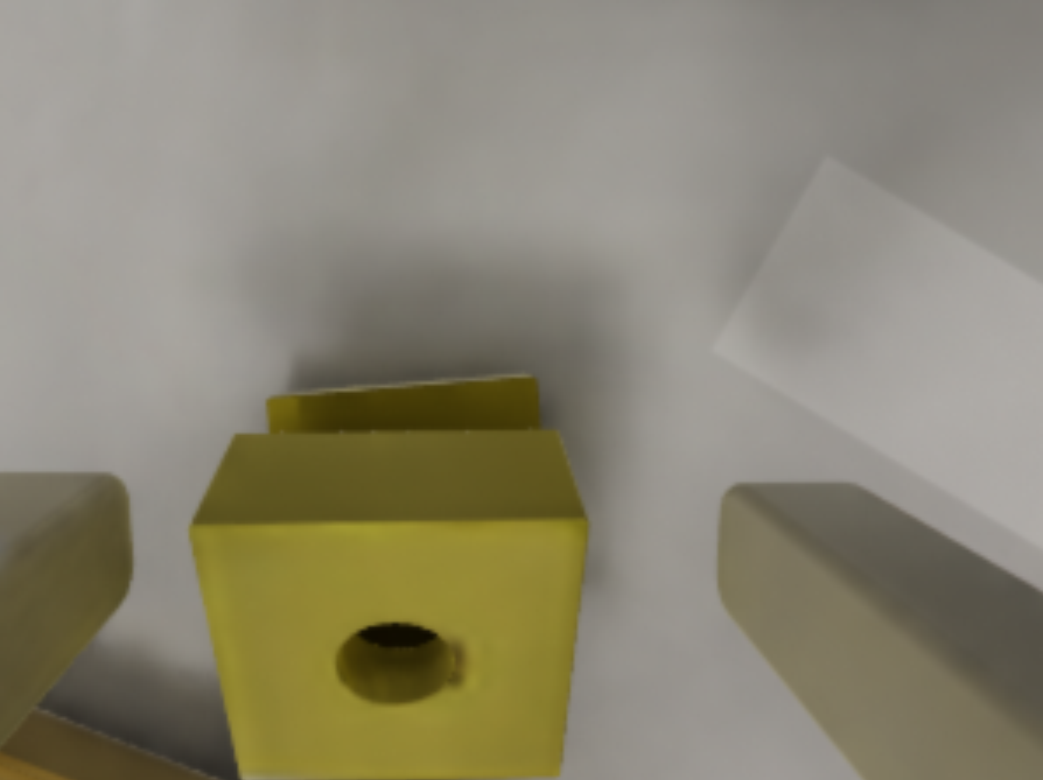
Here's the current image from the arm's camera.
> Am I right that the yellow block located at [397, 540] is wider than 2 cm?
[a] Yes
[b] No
a
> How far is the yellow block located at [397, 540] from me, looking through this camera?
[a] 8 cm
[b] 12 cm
a
